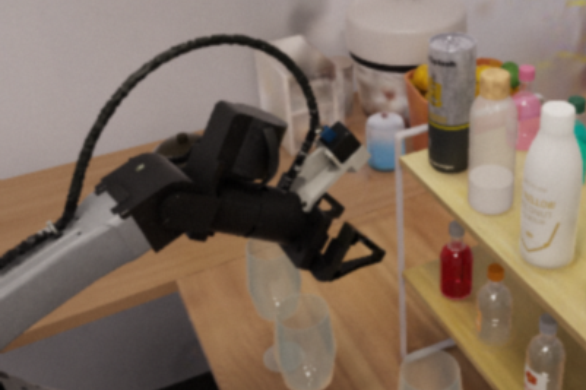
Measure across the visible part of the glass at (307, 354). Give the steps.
Real span ~ 7.2 cm
Edge pixels: (274, 354), (335, 354)
Span in the image = 335 - 274 = 61 px
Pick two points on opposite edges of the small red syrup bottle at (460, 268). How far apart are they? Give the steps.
Real span ~ 4.0 cm
Edge pixels: (440, 268), (473, 268)
Span in the image = 473 - 440 = 33 px
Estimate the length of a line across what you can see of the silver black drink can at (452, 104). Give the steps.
Real span ~ 16.0 cm
Edge pixels: (452, 32), (452, 173)
Span in the image = 173 - 32 = 141 px
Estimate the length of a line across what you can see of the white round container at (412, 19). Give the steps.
Real span ~ 24.9 cm
Edge pixels: (344, 19), (467, 19)
Span in the image = 467 - 344 = 123 px
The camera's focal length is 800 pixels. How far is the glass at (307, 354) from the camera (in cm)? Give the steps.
Depth = focal length * real span / span in the image = 800 * 7.2 / 61 = 94.4 cm
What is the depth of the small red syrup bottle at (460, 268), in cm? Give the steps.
Depth = focal length * real span / span in the image = 800 * 4.0 / 33 = 97.0 cm
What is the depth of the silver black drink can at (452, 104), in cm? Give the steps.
Depth = focal length * real span / span in the image = 800 * 16.0 / 141 = 90.8 cm
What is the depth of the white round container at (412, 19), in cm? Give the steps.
Depth = focal length * real span / span in the image = 800 * 24.9 / 123 = 162.0 cm
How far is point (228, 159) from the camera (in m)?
0.76
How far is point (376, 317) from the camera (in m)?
1.21
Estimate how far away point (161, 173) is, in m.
0.73
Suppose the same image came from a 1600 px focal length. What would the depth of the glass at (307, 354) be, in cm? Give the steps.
Depth = focal length * real span / span in the image = 1600 * 7.2 / 61 = 188.9 cm
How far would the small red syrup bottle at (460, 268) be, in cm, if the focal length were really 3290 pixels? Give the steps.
Depth = focal length * real span / span in the image = 3290 * 4.0 / 33 = 398.8 cm
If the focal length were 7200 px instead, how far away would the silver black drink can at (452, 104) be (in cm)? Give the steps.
Depth = focal length * real span / span in the image = 7200 * 16.0 / 141 = 817.0 cm
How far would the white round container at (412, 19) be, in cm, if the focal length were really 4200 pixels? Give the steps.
Depth = focal length * real span / span in the image = 4200 * 24.9 / 123 = 850.2 cm
